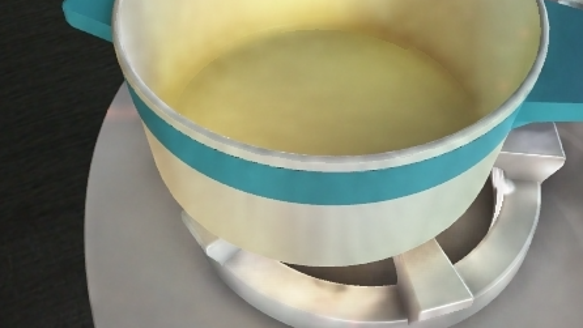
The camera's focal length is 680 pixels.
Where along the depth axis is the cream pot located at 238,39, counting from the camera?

Looking through the camera, the cream pot located at 238,39 is about 271 mm away.

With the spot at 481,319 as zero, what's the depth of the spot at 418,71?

Measured from the camera, the spot at 418,71 sits behind the spot at 481,319 by 35 mm.

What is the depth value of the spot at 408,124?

The depth at the spot at 408,124 is 247 mm.

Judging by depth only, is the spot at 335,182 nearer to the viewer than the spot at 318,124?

Yes

